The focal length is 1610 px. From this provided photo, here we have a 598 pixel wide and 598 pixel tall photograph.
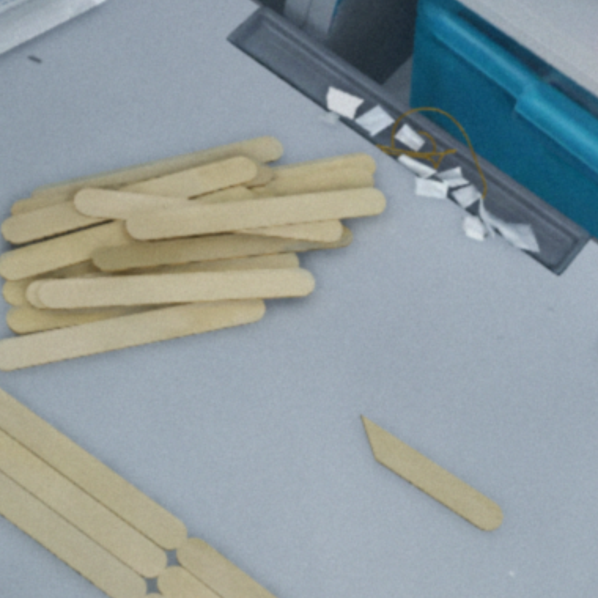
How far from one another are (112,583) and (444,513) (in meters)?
0.18

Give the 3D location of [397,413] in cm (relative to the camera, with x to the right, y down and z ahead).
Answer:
(5.2, 6.1, 86.0)

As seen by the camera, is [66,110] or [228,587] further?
[66,110]

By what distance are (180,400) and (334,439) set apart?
3.28 inches

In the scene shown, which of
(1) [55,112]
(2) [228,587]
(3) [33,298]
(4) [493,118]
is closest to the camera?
(2) [228,587]

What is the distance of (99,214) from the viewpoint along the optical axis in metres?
0.87

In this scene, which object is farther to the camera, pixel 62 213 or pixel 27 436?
pixel 62 213

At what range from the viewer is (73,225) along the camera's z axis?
869 mm

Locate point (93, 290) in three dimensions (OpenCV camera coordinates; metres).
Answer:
(-0.109, -0.005, 0.851)

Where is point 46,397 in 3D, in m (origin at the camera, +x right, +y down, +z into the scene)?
(-0.130, 0.051, 0.826)

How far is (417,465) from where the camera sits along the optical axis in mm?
843

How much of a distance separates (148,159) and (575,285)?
0.831 feet

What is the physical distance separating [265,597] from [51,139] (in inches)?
11.49

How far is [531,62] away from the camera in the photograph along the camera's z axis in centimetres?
102.0

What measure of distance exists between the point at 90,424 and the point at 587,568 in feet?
0.87

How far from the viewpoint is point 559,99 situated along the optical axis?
1006 millimetres

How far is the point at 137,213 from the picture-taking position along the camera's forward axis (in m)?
0.88

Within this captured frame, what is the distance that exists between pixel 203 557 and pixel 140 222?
19.0 cm

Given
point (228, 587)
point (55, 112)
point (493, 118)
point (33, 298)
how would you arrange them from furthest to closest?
1. point (493, 118)
2. point (55, 112)
3. point (33, 298)
4. point (228, 587)

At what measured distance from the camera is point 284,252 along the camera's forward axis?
2.915 ft

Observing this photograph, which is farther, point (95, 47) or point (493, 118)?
point (493, 118)

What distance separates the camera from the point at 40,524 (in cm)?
78.8

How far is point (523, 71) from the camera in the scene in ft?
3.33
